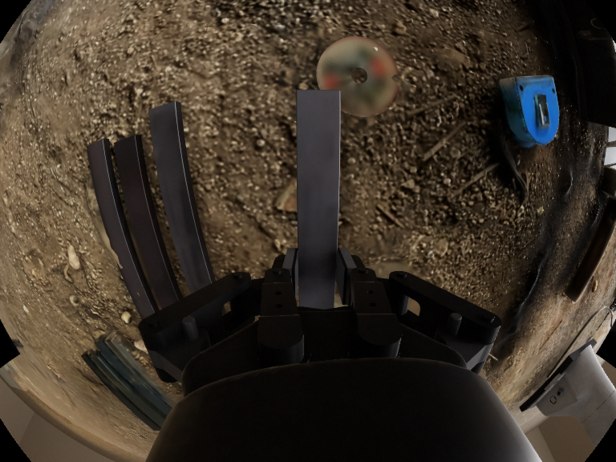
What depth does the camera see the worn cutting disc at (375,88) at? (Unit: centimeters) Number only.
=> 14.8
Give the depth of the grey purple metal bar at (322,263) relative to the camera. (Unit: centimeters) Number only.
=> 15.6
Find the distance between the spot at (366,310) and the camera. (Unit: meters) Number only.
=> 0.075
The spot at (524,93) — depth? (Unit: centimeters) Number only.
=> 12.0
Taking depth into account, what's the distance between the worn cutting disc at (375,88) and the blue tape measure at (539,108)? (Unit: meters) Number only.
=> 0.143
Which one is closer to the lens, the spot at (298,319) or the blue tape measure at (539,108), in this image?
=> spot at (298,319)
